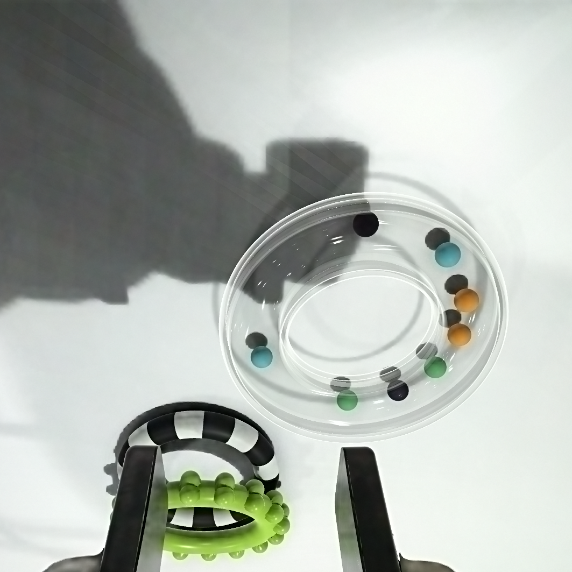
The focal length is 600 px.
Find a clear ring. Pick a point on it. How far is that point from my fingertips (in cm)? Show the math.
Where the fingertips would meet: pixel (250, 466), depth ≈ 13.6 cm
Clear ring: pixel (321, 228), depth ≈ 14.9 cm
Ahead = object depth - fingertip depth = 14.9 - 13.6 = 1.3 cm
Right of the fingertips ≈ 1.8 cm
Down from the fingertips ≈ -5.7 cm
Total distance = √(ahead² + right² + down²) = √(1.3² + 1.8² + (-5.7)²) = 6.1 cm
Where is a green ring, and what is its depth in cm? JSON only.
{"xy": [252, 503], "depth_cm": 20.5}
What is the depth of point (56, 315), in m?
0.189
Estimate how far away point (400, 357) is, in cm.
19.9
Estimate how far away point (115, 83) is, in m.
0.147
